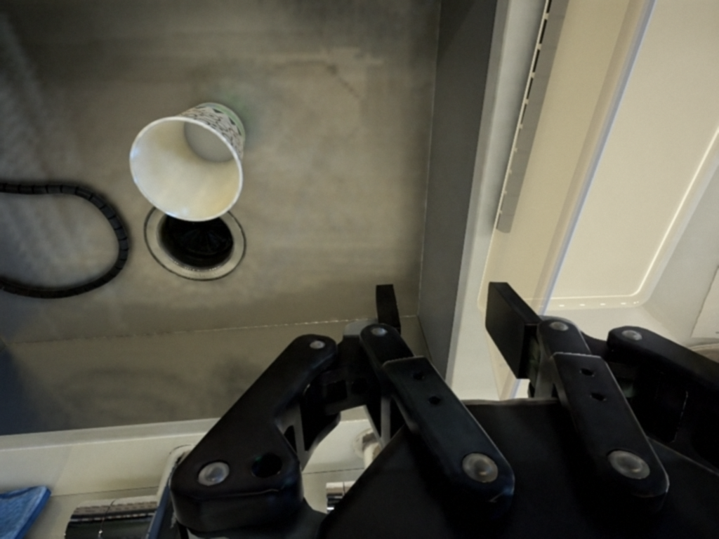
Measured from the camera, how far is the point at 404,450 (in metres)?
0.082

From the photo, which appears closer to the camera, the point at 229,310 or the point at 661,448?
the point at 661,448

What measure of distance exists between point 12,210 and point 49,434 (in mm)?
247

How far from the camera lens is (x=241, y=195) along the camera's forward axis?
0.469m

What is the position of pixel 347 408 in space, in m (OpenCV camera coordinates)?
(-0.004, 0.041, 0.121)

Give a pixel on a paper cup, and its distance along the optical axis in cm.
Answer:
(203, 182), 40.4 cm

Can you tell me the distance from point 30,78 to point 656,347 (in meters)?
0.516

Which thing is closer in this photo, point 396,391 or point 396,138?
point 396,391

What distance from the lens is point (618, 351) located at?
0.378 feet

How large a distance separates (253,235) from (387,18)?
0.897 feet

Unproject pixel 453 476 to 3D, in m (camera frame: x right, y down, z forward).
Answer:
(0.016, 0.034, 0.068)

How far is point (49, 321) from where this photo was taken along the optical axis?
1.763 feet

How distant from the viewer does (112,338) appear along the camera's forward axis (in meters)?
0.554

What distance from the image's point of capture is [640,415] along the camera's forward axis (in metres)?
0.118

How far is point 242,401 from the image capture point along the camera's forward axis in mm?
94

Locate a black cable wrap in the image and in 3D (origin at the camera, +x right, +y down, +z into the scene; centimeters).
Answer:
(104, 210), at (-28.1, -6.6, 45.3)

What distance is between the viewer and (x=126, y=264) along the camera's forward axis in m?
0.504

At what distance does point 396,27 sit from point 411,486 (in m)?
0.410

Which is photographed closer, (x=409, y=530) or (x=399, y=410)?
(x=409, y=530)
